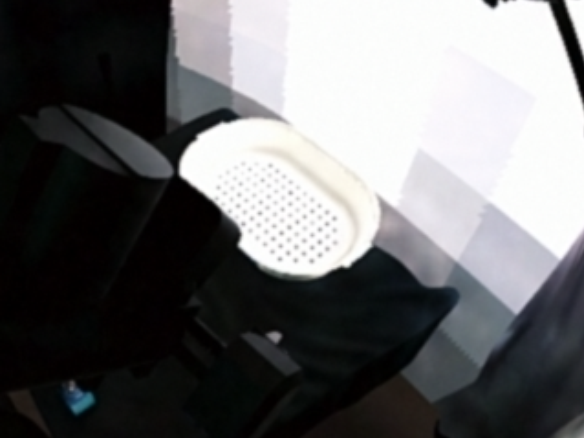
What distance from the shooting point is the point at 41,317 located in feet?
0.624

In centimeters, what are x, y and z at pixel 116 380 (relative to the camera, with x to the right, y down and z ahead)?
(-20.3, 20.2, 58.3)

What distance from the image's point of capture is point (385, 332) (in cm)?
66.7

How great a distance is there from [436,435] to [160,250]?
4.202 feet

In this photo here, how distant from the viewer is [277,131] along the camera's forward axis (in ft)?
2.733

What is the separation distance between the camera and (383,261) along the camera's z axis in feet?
2.424

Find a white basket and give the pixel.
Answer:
(341, 193)

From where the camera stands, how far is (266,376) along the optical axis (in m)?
0.250

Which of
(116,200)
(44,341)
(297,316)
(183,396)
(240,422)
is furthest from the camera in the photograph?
(297,316)

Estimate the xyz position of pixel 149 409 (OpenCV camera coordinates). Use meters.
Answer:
(-0.157, 0.229, 0.567)

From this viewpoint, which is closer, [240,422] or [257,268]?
[240,422]

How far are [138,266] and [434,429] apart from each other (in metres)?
1.293

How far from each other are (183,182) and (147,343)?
0.085m

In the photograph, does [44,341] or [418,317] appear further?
[418,317]

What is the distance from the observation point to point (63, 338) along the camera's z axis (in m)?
0.199

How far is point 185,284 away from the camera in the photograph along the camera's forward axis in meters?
0.251

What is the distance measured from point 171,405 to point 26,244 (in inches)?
18.23

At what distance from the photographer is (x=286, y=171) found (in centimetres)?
82.9
